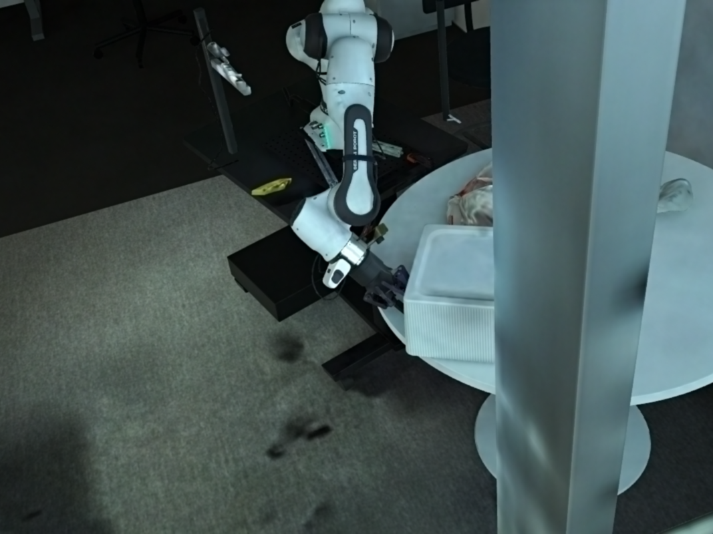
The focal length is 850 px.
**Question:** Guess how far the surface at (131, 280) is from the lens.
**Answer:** About 3.4 metres from the camera.

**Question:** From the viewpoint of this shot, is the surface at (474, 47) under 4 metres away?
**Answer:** yes

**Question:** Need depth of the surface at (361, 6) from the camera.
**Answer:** The depth is 2.0 metres.

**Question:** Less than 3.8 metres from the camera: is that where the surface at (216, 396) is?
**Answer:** yes

